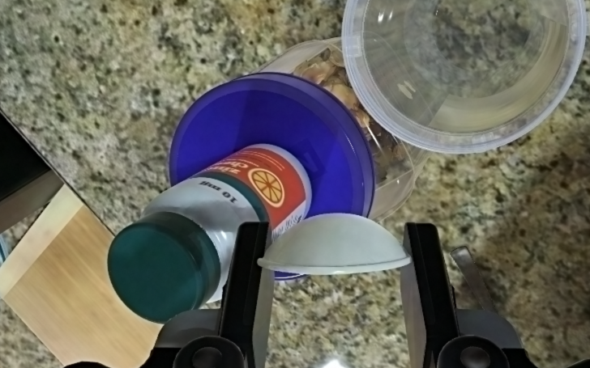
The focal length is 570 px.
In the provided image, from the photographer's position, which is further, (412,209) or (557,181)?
(412,209)

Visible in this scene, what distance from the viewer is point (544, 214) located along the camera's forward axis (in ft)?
1.394

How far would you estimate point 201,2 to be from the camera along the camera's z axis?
474mm

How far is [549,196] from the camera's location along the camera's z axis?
42.0cm

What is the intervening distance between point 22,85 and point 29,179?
0.101 m

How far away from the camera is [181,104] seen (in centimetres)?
51.0

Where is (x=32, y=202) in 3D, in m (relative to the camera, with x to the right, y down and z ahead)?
(-0.299, 0.021, 0.676)

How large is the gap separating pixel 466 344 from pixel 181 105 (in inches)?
17.39

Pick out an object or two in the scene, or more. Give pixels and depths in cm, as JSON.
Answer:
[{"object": "colourless cup", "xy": [502, 78], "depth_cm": 37.3}, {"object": "metal spoon", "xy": [474, 280], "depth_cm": 45.6}]

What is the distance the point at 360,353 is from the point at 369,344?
0.015m

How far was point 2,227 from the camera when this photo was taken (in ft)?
2.213

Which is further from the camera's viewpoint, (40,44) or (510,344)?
(40,44)

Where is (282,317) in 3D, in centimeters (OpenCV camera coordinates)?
(-1.1, 12.5, 54.0)

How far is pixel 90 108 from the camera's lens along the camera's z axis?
546 millimetres

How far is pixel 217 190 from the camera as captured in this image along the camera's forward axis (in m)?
0.229

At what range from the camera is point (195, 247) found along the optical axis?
204 mm

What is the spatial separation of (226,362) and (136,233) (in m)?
0.116

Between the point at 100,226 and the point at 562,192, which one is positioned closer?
the point at 562,192
